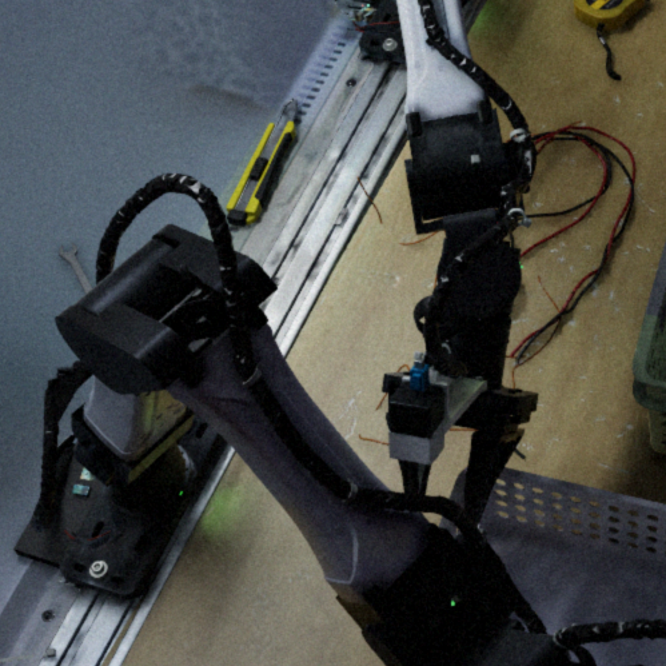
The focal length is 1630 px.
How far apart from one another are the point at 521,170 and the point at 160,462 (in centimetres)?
37.8

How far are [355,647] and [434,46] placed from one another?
46.2 cm

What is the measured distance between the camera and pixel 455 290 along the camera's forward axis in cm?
108.3

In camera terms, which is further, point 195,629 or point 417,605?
point 195,629

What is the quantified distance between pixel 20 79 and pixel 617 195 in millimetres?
637

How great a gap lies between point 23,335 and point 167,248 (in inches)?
20.67

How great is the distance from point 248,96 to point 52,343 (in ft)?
1.080

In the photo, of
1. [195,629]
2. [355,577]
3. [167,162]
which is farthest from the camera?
[167,162]

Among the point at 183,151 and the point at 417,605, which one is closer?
the point at 417,605

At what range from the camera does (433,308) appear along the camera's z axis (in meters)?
1.018

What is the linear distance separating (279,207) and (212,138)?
120 millimetres

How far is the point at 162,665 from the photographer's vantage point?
4.214 feet

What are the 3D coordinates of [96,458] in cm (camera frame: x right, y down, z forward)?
(-17.6, 9.3, 123.6)

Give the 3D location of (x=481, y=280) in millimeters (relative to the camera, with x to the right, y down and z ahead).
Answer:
(99, -35, 1081)

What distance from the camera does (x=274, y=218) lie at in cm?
152.6

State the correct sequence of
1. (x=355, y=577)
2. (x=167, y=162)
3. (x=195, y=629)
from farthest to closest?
(x=167, y=162) > (x=195, y=629) > (x=355, y=577)

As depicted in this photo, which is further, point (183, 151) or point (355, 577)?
point (183, 151)

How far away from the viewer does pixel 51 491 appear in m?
1.233

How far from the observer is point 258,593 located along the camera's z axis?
1306 millimetres

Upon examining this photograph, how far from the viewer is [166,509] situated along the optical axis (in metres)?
1.335

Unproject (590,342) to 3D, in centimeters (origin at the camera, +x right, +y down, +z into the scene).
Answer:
(22.2, 0.8, 139.4)

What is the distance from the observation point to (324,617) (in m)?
1.284

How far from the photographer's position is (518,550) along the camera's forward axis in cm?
127.9
